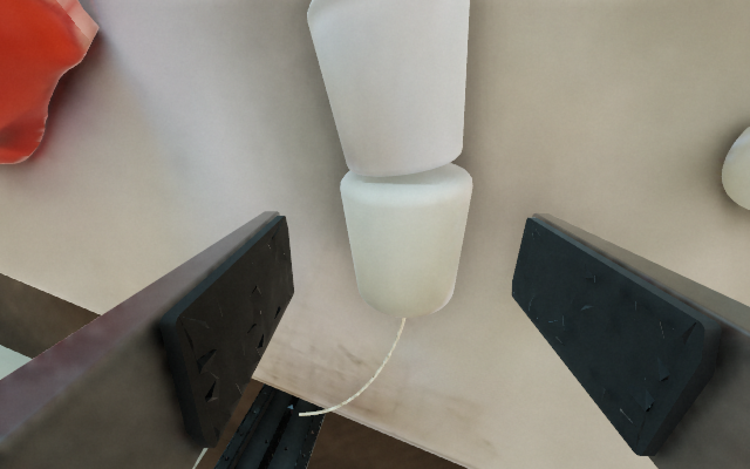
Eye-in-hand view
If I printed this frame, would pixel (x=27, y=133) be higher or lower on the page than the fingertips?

Higher.

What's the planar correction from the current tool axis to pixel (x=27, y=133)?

Left 15.6cm; up 3.1cm.

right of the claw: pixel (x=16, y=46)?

No.

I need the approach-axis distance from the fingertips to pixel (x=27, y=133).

About 5.4cm.

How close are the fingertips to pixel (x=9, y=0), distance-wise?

About 13.9cm.

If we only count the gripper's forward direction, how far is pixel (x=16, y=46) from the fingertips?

About 3.2cm.

